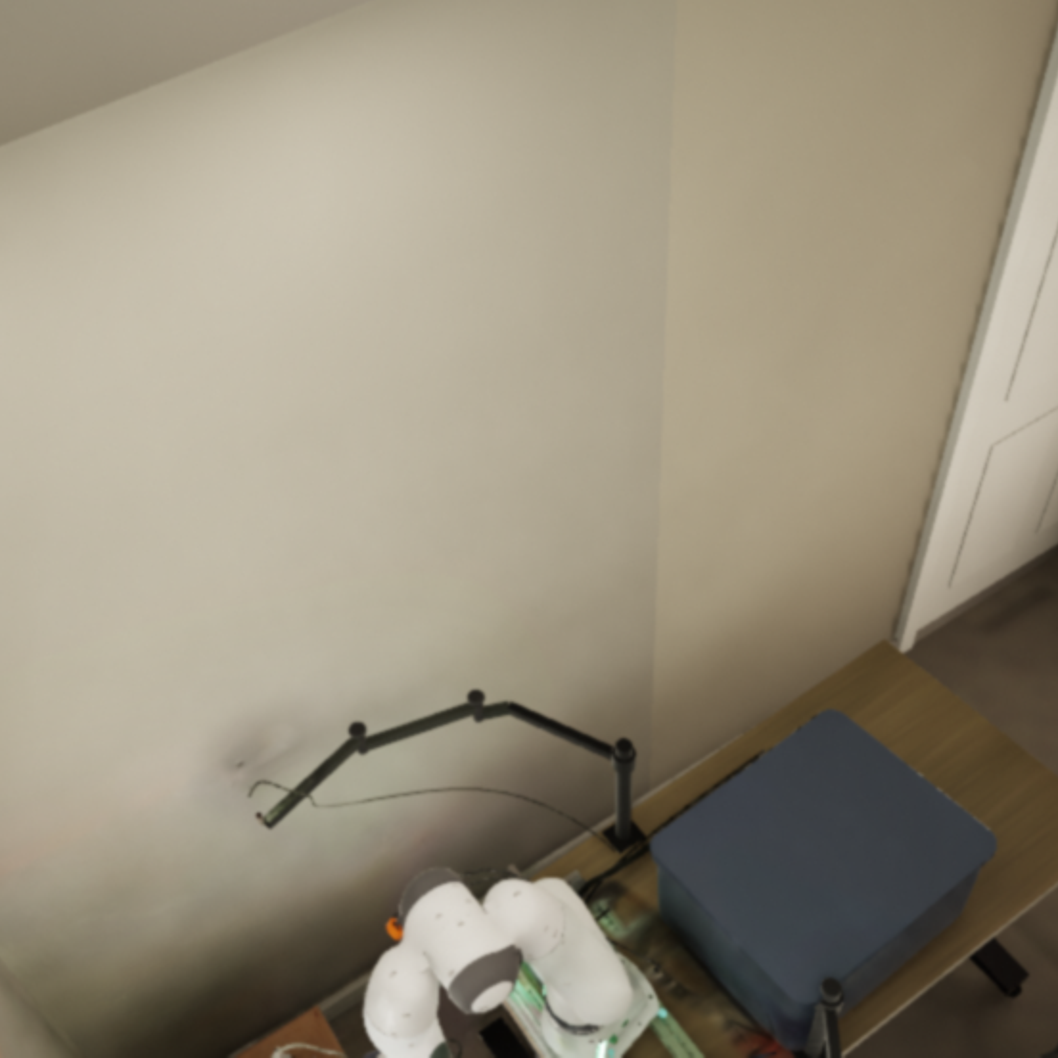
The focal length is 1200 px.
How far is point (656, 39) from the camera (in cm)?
177.2
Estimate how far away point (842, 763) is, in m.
2.289
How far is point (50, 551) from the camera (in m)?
1.776
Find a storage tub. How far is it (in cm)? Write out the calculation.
Pixel: (888, 859)
Endpoints: (704, 964), (923, 776)
Apparent span = √((923 - 704)² + (964 - 776)²) = 289 px
Actual span ≈ 54.1 cm
Distance = focal length · actual span / apparent span = 1200 · 54.1 / 289 = 224.6 cm
